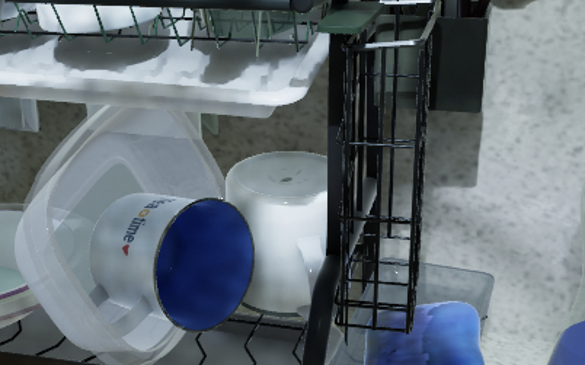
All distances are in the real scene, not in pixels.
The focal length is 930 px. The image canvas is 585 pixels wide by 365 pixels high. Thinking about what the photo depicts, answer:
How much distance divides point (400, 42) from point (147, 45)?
9.48 inches

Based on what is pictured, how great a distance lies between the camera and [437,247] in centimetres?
80.9

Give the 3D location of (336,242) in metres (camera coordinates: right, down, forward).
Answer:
(0.029, 0.039, 0.617)

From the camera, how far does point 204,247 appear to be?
2.379ft

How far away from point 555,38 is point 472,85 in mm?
106

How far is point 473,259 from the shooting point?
0.802m

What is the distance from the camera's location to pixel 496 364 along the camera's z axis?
2.543 ft

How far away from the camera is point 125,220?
66.9cm

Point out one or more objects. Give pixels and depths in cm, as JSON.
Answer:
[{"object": "white mug", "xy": [138, 237], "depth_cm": 65.0}]

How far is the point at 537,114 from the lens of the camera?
0.741m

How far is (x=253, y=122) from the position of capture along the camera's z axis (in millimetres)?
822

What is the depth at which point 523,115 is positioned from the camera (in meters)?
0.745

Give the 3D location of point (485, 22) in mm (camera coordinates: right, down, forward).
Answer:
(132, -110, 637)
